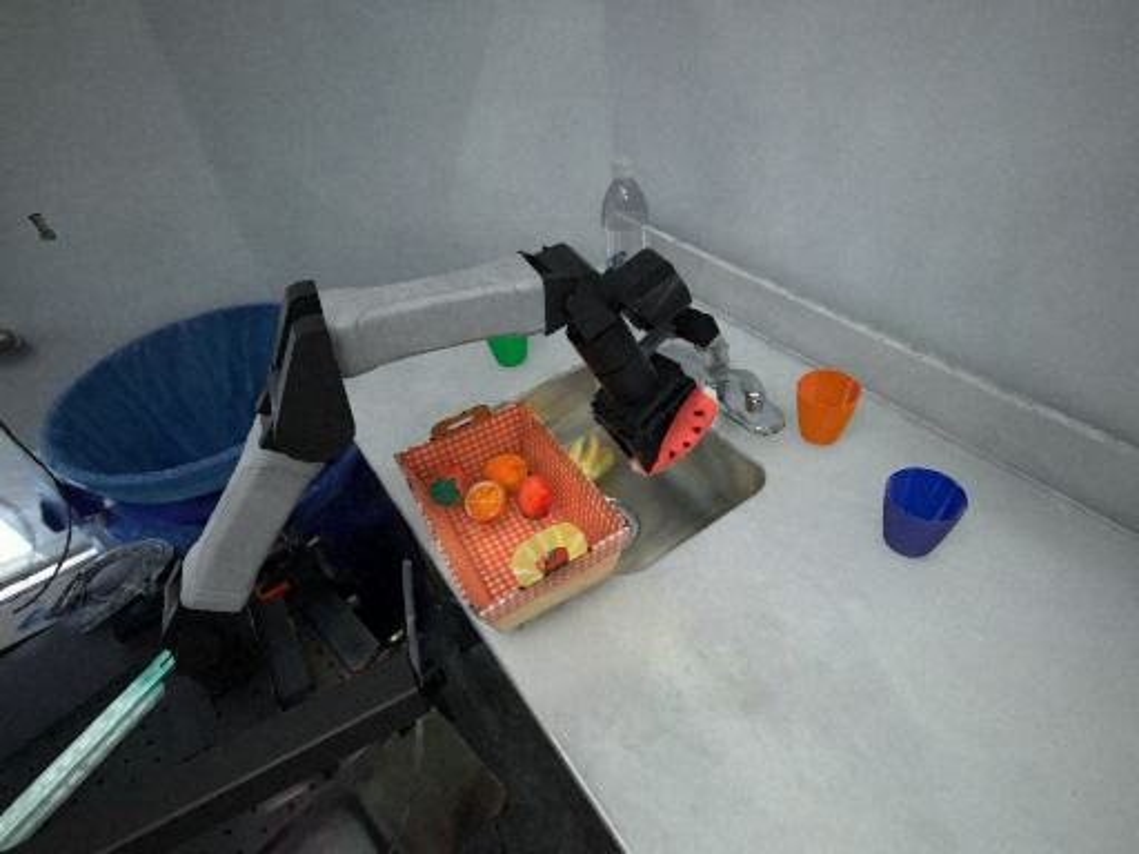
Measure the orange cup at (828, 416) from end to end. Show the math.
Physical size: about 9.9 cm
Edge pixels: (828, 369), (828, 444)
Apparent size = 444 - 369 = 75 px
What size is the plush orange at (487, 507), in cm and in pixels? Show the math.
Physical size: about 5.4 cm
Edge pixels: (487, 480), (487, 524)
Apparent size = 524 - 480 = 44 px
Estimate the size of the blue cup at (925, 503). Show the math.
Physical size: about 9.3 cm
Edge pixels: (925, 469), (925, 555)
Apparent size = 555 - 469 = 86 px
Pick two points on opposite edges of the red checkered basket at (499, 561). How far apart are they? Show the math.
Physical size: about 18.0 cm
Edge pixels: (438, 545), (582, 467)
Apparent size = sqrt((582 - 438)^2 + (545 - 467)^2) = 164 px
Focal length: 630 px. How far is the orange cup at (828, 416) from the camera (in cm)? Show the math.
Depth = focal length * physical size / apparent size = 630 * 9.9 / 75 = 83.2 cm
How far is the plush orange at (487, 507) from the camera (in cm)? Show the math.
Depth = focal length * physical size / apparent size = 630 * 5.4 / 44 = 77.3 cm
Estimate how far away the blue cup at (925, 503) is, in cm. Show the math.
Depth = focal length * physical size / apparent size = 630 * 9.3 / 86 = 68.1 cm
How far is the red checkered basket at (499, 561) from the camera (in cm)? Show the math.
Depth = focal length * physical size / apparent size = 630 * 18.0 / 164 = 69.1 cm
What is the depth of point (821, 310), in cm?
90.9
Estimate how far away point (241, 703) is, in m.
0.66
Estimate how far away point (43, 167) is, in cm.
118.9
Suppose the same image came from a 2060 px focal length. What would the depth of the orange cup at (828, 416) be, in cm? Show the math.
Depth = focal length * physical size / apparent size = 2060 * 9.9 / 75 = 271.9 cm
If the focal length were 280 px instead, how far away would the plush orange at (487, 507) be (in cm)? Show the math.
Depth = focal length * physical size / apparent size = 280 * 5.4 / 44 = 34.4 cm
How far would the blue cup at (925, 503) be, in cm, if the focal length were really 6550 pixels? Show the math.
Depth = focal length * physical size / apparent size = 6550 * 9.3 / 86 = 708.3 cm
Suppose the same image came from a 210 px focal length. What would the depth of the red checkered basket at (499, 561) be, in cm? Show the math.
Depth = focal length * physical size / apparent size = 210 * 18.0 / 164 = 23.0 cm
